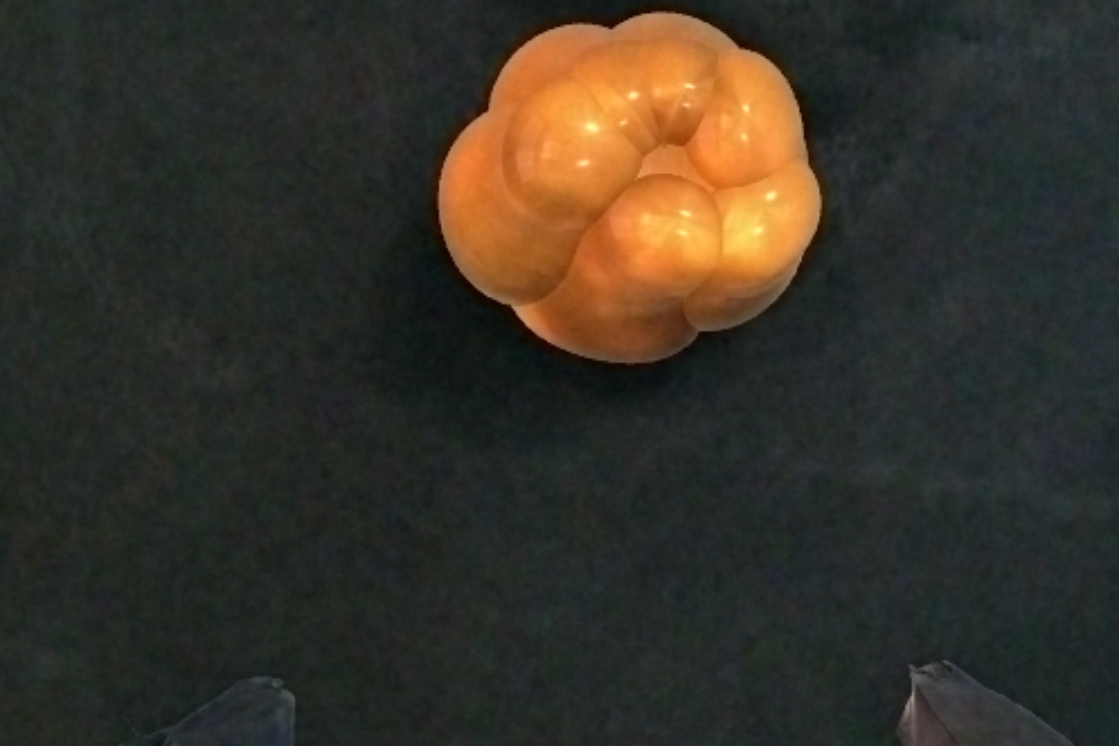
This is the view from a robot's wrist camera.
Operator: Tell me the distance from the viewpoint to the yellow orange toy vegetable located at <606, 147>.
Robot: 0.150 m
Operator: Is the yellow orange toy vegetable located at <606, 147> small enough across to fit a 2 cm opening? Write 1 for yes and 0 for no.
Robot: 0
